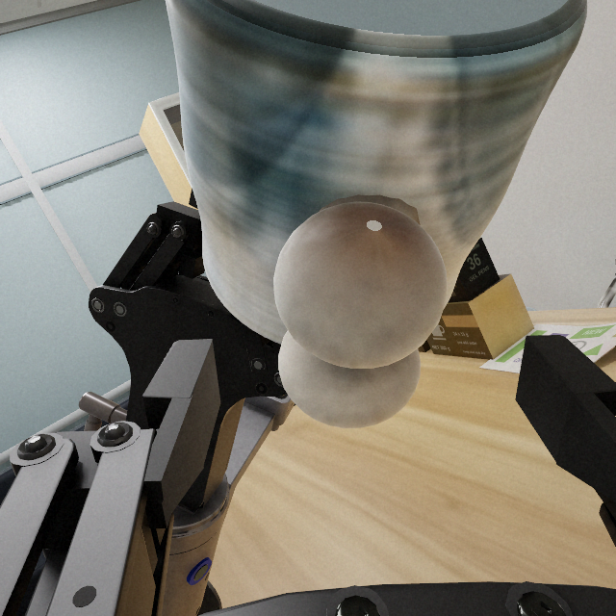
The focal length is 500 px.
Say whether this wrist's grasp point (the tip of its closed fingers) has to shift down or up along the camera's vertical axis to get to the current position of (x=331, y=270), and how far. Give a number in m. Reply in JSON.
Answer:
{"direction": "up", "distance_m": 0.020}

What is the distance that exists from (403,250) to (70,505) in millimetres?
64

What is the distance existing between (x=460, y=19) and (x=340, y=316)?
5.4 centimetres

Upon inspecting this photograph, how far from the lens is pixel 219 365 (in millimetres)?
190

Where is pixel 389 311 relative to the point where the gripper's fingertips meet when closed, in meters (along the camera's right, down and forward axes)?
(0.002, -0.013, -0.012)

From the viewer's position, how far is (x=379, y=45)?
0.08 meters

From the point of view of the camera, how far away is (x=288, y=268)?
0.09 meters

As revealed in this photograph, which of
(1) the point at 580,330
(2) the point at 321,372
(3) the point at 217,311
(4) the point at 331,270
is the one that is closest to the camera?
(4) the point at 331,270

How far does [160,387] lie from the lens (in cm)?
8.1

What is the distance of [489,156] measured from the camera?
0.10 meters

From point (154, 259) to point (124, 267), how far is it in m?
0.01

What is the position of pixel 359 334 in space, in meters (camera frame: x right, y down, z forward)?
(0.009, 0.005, 0.087)

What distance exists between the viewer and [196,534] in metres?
0.21

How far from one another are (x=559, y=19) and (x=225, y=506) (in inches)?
8.61

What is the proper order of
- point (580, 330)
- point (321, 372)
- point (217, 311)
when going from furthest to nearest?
point (580, 330)
point (217, 311)
point (321, 372)

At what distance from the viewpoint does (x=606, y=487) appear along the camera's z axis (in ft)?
0.23

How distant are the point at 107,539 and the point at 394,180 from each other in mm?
77

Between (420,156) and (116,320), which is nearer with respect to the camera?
(420,156)

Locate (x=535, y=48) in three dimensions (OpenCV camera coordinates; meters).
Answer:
(0.039, -0.045, 0.085)

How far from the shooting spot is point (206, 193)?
0.402 ft

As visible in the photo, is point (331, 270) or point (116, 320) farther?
point (116, 320)

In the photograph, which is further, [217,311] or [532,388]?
[217,311]

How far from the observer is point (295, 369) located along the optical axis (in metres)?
0.12

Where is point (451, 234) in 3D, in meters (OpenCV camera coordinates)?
(0.034, -0.017, 0.116)

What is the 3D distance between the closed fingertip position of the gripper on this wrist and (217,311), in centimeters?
9.7

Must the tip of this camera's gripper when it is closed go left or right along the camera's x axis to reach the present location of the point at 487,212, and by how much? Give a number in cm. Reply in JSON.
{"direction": "right", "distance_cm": 3.2}

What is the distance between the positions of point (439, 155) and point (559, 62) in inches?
1.08
